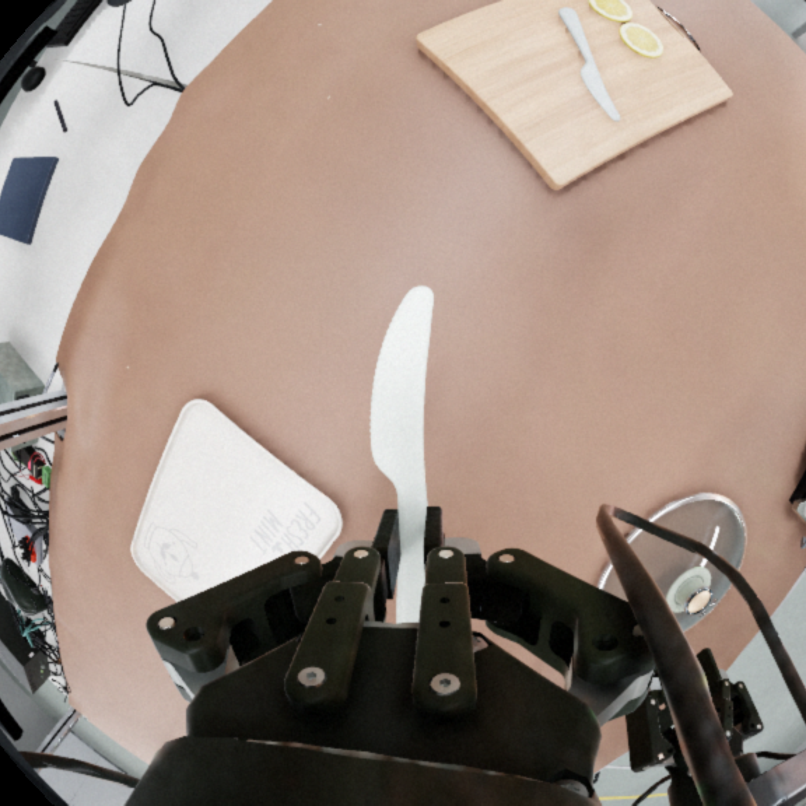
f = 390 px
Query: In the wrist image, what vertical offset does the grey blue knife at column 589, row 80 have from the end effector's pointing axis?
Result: Up 373 millimeters
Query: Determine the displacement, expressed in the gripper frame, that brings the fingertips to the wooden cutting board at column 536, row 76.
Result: Right 110 millimeters, up 370 millimeters, forward 187 millimeters
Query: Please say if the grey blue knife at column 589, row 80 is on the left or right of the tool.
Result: Right
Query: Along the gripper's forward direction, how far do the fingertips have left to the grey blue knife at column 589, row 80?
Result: 183 millimeters
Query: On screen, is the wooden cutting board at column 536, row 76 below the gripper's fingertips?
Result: No
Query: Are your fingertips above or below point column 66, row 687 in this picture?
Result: Above
